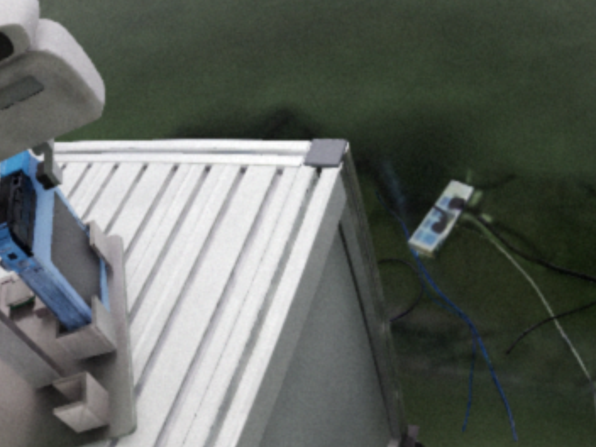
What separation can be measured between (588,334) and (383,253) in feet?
1.747

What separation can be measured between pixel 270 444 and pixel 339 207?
0.749ft

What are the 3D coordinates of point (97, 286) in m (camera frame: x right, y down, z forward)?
(-0.174, 0.055, 0.519)

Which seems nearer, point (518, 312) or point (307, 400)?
point (307, 400)

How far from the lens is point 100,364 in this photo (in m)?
0.489

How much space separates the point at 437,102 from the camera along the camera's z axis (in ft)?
6.073

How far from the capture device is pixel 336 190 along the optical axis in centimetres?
58.0

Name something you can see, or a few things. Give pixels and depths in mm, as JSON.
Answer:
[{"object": "blue black computer component", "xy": [66, 266], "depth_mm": 467}, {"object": "grey parts holder", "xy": [21, 413], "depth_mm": 472}]

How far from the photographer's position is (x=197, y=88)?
2.220 m

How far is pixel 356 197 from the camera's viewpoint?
64.7 cm

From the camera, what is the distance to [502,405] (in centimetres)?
119.6

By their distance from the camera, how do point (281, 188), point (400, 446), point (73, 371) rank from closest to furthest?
point (73, 371), point (281, 188), point (400, 446)

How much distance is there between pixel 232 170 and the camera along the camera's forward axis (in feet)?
2.032

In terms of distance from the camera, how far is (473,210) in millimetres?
1547

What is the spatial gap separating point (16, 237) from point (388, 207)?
129.5 centimetres

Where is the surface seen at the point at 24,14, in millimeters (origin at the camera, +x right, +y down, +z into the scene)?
(-162, -132, 341)

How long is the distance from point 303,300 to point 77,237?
20.2 centimetres

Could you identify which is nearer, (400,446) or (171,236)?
(171,236)
